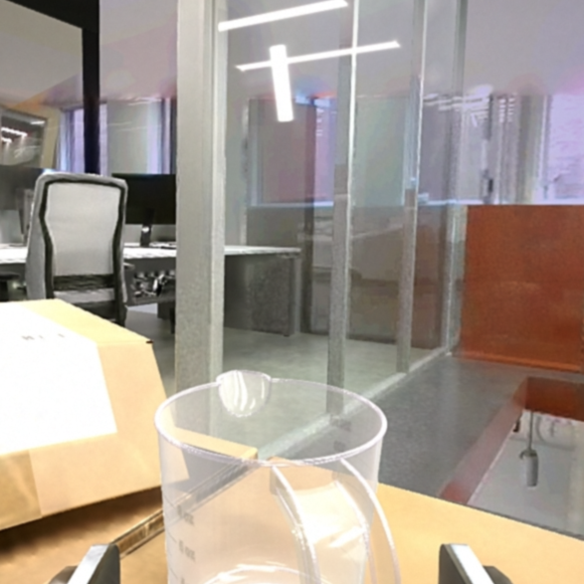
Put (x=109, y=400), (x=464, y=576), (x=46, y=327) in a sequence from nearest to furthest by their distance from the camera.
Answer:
(x=464, y=576) → (x=109, y=400) → (x=46, y=327)

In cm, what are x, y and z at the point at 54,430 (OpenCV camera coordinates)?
(-11.5, 6.7, 27.1)

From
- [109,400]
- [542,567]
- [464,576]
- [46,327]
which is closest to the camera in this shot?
[464,576]

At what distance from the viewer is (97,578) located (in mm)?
131

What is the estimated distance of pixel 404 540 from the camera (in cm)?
27.5

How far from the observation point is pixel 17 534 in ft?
0.884

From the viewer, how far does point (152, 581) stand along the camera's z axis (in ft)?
0.788

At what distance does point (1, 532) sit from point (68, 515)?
0.102 ft

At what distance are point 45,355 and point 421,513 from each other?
211mm

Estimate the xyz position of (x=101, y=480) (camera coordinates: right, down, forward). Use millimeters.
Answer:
(-92, 91, 273)

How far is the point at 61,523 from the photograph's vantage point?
28.1cm

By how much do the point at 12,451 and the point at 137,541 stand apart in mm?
76

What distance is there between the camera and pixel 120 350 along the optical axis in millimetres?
312

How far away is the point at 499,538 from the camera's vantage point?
27.9 cm

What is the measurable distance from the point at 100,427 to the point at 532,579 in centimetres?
21.2

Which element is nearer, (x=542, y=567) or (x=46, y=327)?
(x=542, y=567)

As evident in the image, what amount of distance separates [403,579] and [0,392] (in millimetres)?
201

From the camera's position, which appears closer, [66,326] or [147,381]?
[147,381]

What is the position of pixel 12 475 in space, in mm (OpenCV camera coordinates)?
(-125, 82, 251)

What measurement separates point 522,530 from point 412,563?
0.068 m

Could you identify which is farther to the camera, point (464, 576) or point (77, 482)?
point (77, 482)

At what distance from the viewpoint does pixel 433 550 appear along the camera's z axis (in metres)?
0.268

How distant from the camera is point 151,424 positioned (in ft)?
0.994
